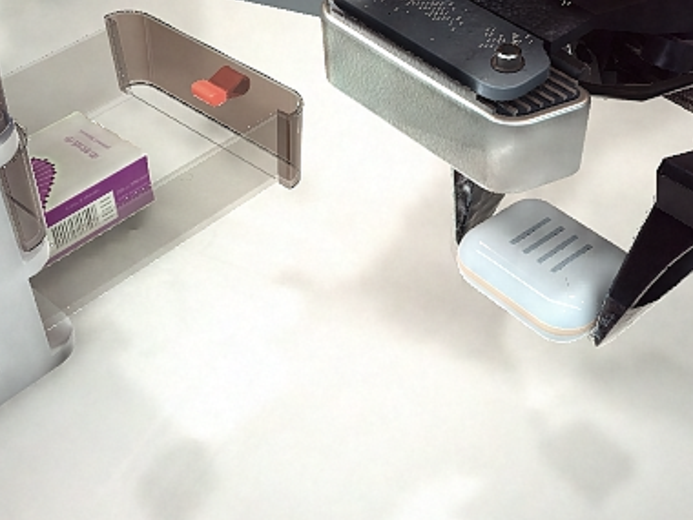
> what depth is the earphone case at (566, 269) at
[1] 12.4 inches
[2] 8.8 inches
1
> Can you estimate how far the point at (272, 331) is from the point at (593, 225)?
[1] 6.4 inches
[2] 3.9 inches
1
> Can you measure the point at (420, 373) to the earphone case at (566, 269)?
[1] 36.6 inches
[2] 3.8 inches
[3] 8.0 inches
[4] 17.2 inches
2
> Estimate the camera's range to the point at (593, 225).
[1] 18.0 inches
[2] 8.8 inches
1
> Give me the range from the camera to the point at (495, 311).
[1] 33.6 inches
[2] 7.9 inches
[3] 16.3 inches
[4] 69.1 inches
3
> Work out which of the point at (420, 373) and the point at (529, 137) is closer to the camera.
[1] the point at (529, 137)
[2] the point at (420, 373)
1
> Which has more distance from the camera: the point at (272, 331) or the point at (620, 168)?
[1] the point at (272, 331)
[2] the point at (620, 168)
2
